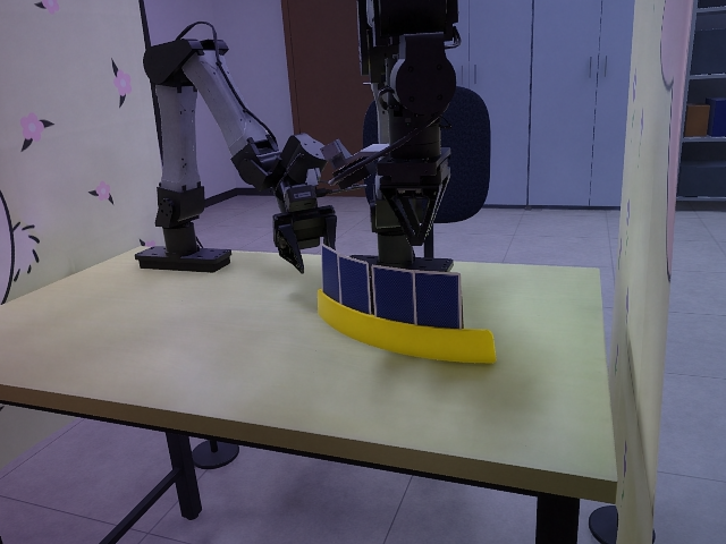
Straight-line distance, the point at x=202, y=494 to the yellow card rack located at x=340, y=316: 107.4cm.
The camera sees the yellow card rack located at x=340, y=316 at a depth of 84.3cm.
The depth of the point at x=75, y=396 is 72.6cm.
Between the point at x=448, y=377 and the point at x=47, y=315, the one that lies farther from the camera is the point at x=47, y=315.
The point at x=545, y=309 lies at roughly 88.8cm from the camera.
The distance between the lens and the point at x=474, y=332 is 72.9cm.
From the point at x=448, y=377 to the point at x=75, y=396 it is 46.2cm.
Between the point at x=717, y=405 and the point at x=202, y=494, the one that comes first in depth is the point at x=202, y=494.
